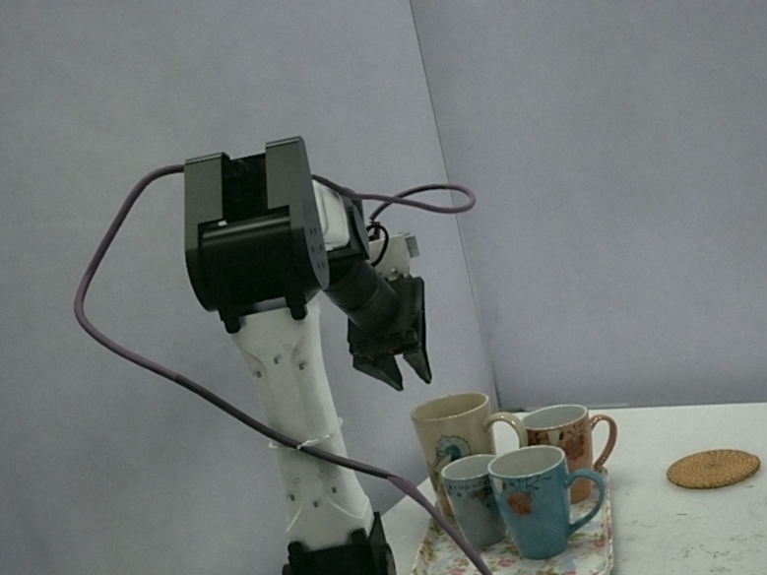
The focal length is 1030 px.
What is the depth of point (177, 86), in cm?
110.4
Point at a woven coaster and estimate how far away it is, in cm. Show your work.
Position in the image: (715, 471)
Endpoints: (666, 474), (760, 464)
Span in the image = √((760 - 666)² + (474 - 464)²) = 95 px
Actual span ≈ 11.0 cm
Distance from the camera = focal length × actual span / span in the image = 1030 × 11.0 / 95 = 119.3 cm
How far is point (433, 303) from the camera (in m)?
1.526
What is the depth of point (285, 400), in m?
0.780
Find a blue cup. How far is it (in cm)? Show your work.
Position in the image: (528, 498)
Endpoints: (502, 516), (600, 476)
Span in the image = √((600 - 502)² + (516 - 476)²) = 106 px
Actual span ≈ 11.0 cm
Distance from the camera = focal length × actual span / span in the image = 1030 × 11.0 / 106 = 106.9 cm
